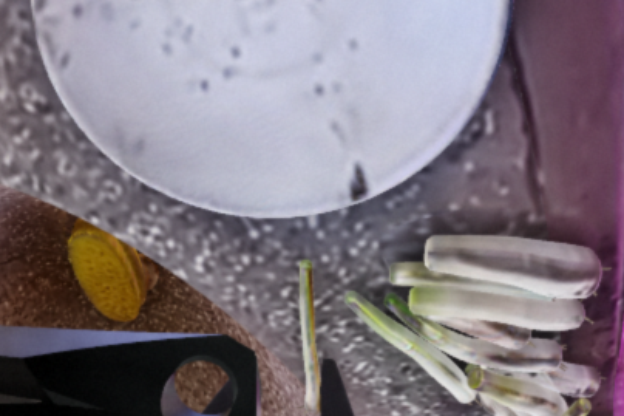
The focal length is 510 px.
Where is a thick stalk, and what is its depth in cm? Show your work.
Position in the image: (530, 266)
Endpoints: (513, 284), (521, 238)
Size in pixels = sqrt((521 - 513)^2 + (284 - 238)^2) = 47 px
True size ≈ 1.4 cm
Depth = focal length * true size / size in pixels = 510 * 1.4 / 47 = 15.2 cm
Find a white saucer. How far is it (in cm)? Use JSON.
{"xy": [190, 37], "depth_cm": 11.1}
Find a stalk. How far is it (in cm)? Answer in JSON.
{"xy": [309, 328], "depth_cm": 17.5}
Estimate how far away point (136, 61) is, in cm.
11.1
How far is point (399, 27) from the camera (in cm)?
10.8
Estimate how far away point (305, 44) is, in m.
0.113
